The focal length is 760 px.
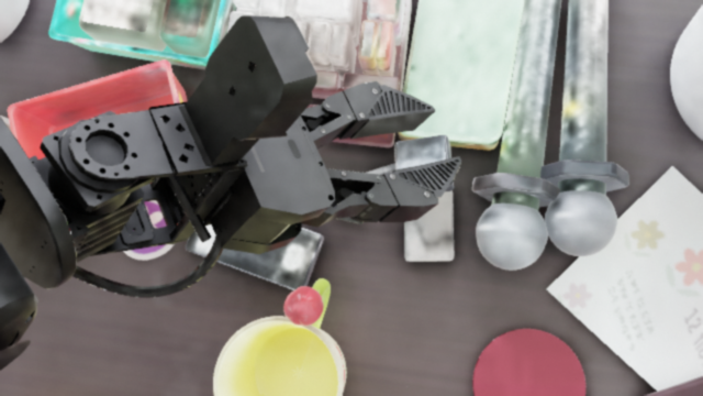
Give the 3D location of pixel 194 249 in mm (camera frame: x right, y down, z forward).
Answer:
(-133, 43, 650)

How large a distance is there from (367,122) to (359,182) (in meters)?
0.053

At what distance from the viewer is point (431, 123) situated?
0.623 metres

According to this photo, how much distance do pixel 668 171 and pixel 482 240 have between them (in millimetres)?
171

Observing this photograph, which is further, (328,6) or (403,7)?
(403,7)

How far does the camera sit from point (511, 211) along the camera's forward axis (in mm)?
591

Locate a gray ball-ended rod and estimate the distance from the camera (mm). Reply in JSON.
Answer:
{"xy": [582, 142], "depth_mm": 601}

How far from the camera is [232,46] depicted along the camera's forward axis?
0.368 metres

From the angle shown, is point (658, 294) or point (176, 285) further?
point (658, 294)

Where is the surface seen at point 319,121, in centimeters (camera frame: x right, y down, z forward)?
(-2.1, -4.9, 49.6)

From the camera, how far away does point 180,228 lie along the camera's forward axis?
45.8 cm

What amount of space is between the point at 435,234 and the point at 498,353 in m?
0.109

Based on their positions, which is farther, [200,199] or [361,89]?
[361,89]

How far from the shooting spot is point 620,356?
615 mm

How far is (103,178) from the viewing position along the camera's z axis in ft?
1.191

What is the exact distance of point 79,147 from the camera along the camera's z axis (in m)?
0.363

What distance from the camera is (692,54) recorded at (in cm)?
57.3

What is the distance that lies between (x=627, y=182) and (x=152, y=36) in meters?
0.413
